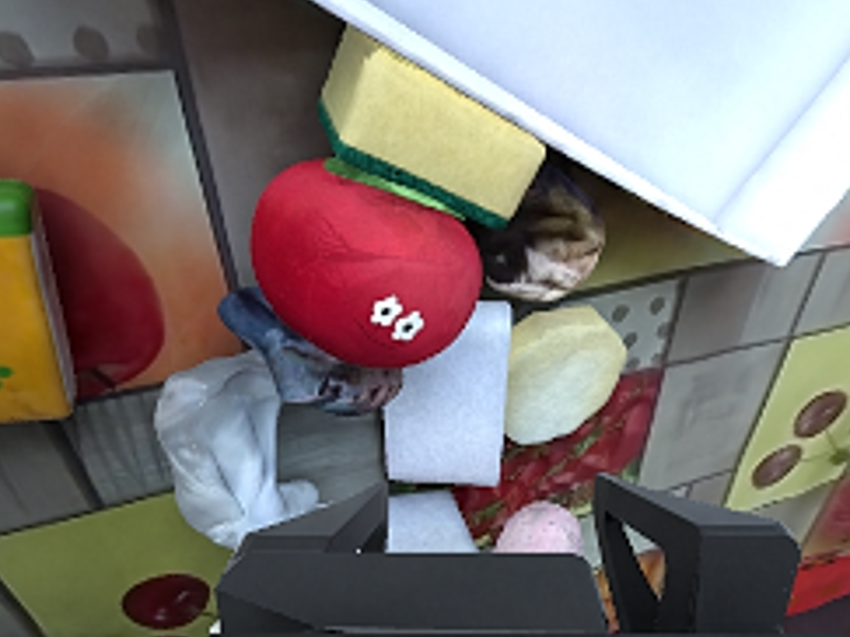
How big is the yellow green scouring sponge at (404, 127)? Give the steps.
Physical span ≈ 6.6 cm
Opposite edges: (326, 80), (520, 198)
Span in the image = sqrt((520 - 326)^2 + (198 - 80)^2) = 227 px
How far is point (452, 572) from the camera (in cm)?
11.8
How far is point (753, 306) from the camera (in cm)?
33.4
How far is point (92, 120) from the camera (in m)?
0.18
